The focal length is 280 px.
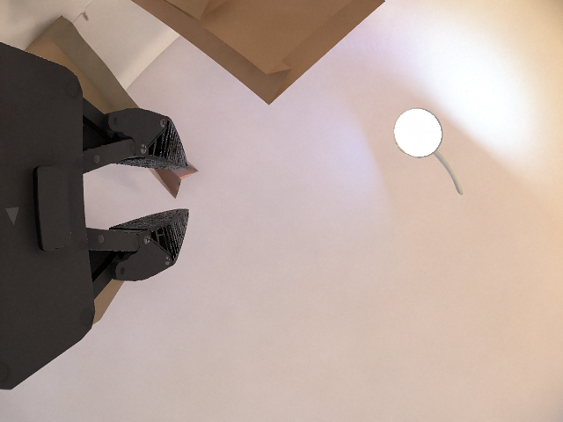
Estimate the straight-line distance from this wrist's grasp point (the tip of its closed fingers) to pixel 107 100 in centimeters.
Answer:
16.5

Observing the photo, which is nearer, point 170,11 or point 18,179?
point 18,179

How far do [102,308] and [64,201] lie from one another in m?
0.42

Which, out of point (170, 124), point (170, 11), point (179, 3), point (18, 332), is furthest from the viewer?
point (170, 11)

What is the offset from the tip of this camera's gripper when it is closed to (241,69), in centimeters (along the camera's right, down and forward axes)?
(3.4, -11.7, 4.6)

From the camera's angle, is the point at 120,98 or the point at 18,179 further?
the point at 120,98

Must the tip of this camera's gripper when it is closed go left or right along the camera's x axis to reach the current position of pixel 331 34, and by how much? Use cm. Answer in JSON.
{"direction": "right", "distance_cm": 12.5}

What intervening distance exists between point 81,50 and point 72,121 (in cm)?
30.4

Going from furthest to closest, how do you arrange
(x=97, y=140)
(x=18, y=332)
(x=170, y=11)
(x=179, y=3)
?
(x=170, y=11) → (x=179, y=3) → (x=97, y=140) → (x=18, y=332)

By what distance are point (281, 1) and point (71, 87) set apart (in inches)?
8.00

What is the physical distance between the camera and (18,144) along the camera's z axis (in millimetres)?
44

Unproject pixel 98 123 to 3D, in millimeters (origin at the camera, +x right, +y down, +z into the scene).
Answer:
(-74, -35, 95)

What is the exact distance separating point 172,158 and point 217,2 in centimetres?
14.0

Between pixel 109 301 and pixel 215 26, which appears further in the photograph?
pixel 109 301

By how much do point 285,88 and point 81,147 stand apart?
219 millimetres

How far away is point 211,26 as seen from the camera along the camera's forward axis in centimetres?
19.3

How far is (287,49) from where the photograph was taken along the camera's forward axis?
7.54 inches

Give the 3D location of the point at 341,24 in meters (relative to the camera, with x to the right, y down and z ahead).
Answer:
(0.067, -0.207, 0.262)

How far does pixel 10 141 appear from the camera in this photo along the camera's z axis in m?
0.04

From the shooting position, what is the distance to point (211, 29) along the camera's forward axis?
0.633ft

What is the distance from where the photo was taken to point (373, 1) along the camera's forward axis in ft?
0.86

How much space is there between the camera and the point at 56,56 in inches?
9.44

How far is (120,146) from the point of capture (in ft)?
0.34

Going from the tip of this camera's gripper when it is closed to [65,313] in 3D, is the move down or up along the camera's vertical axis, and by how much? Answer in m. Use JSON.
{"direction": "down", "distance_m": 0.044}

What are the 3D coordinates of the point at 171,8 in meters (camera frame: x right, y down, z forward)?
(-0.119, -0.218, 0.234)

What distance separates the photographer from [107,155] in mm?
97
